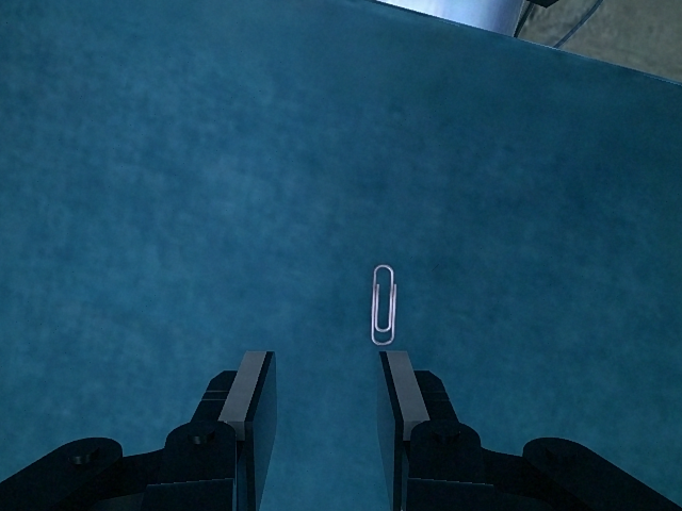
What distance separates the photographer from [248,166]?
0.666 ft

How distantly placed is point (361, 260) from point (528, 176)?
6.1 centimetres

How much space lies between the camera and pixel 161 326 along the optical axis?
212mm

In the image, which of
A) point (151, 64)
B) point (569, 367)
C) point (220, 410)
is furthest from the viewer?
point (569, 367)

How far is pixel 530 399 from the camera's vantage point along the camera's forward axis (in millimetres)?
219

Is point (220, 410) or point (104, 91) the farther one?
point (104, 91)

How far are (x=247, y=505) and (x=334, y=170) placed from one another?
11.3 centimetres

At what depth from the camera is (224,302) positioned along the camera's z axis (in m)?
0.211

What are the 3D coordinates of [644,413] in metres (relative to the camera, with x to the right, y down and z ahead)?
(0.106, 0.055, 0.220)

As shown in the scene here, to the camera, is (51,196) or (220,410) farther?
(51,196)

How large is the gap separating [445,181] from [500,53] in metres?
0.043

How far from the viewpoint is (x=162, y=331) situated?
212 mm

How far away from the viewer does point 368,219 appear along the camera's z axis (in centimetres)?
20.7

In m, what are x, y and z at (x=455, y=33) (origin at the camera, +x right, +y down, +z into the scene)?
(0.036, -0.070, 0.197)

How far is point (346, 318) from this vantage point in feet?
0.698

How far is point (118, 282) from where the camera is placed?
209 mm

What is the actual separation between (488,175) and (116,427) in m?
0.153
